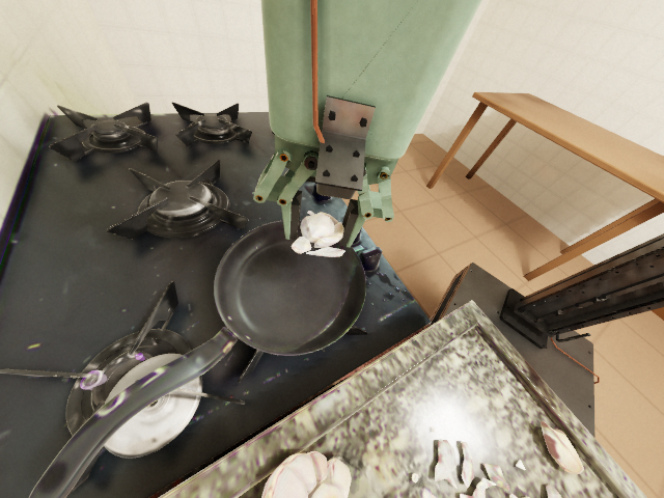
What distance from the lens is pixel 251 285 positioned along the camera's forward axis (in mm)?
277

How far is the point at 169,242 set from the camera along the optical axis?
0.337 m

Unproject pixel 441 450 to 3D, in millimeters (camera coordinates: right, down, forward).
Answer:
(95, 174, 182)

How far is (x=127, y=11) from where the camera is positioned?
1061 mm

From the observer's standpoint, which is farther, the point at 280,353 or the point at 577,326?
the point at 577,326

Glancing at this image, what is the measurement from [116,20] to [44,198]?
1.435 meters

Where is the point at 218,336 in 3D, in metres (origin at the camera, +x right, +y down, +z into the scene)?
(-0.113, 0.087, 0.209)

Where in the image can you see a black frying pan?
[272, 299]

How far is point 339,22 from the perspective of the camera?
0.091 m

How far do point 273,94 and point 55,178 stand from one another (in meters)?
0.522

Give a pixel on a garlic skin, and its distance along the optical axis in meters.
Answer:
[441,469], 0.175 meters

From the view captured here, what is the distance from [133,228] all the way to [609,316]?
121.1 centimetres

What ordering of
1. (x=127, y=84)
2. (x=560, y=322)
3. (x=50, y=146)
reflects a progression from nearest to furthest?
1. (x=50, y=146)
2. (x=560, y=322)
3. (x=127, y=84)

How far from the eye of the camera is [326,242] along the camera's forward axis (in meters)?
0.207

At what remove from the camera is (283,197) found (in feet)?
0.575

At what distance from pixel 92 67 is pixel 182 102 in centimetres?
70.3

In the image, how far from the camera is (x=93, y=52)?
85.8 centimetres

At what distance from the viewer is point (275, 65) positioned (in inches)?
4.18

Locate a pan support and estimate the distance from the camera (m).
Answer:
(165, 313), 0.260 m
